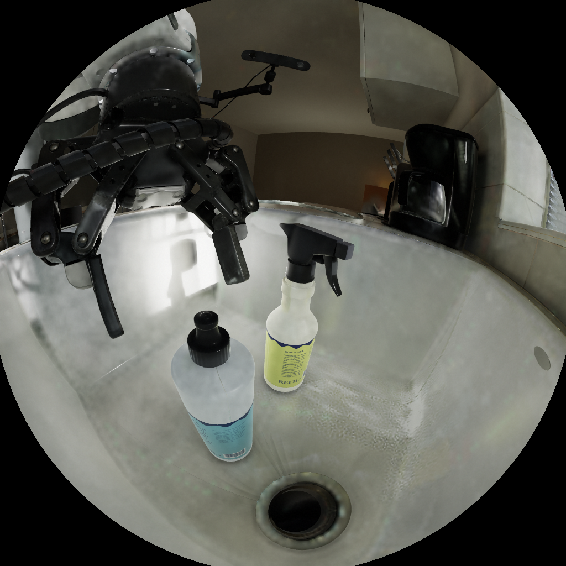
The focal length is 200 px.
Question: Give me the depth of point (239, 151).
Answer: 0.129 metres.

Question: Is it the case that the blue soap bottle at (232, 411) lies farther from the camera than the black coffee maker at (458, 173)?
Answer: No.

Question: What distance is there between the blue soap bottle at (232, 411) and the spray bottle at (290, 370)?
Answer: 0.154 metres.

Question: Compute the norm of the vector from the black coffee maker at (458, 173) to point (177, 118).
Answer: 0.448 metres.

Question: Give me the depth of the spray bottle at (290, 370).
Answer: 0.257 metres.

Question: Which object, point (218, 100) or point (202, 208), has more distance to the camera?
Answer: Point (218, 100).

Question: Quick one: point (333, 258) or point (177, 118), which is farther out from the camera?
Answer: Point (333, 258).

